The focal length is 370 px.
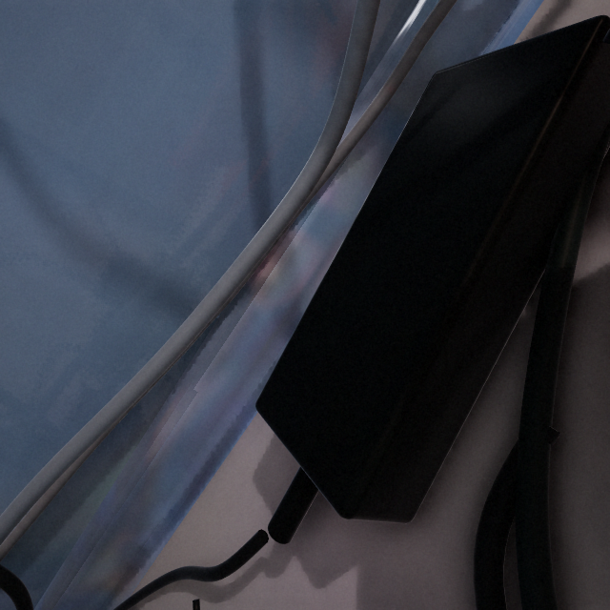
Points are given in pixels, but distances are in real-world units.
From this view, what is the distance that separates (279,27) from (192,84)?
38mm

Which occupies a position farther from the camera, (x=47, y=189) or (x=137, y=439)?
(x=137, y=439)

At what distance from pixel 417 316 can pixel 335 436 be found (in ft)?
0.124

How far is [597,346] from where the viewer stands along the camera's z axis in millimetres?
86

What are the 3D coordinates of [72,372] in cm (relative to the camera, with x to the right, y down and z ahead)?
(-10.0, 2.9, 15.8)

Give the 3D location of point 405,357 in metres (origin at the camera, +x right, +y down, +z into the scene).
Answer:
(0.024, 0.013, 0.089)

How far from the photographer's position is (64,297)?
144 mm

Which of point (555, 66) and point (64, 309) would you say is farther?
point (64, 309)

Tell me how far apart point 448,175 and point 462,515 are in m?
0.090

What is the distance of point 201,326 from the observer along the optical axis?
124mm

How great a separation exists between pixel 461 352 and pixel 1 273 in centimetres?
15.5

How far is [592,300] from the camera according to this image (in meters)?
0.091

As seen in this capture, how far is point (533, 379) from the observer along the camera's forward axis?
0.286ft

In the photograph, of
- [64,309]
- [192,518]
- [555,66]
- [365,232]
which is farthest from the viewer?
[192,518]

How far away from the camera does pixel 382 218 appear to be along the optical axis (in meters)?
0.116

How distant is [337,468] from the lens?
9.2 centimetres

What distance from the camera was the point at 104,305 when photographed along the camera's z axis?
15.1 cm

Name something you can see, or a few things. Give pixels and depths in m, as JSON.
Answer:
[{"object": "black power adapter", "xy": [404, 389], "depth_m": 0.086}]
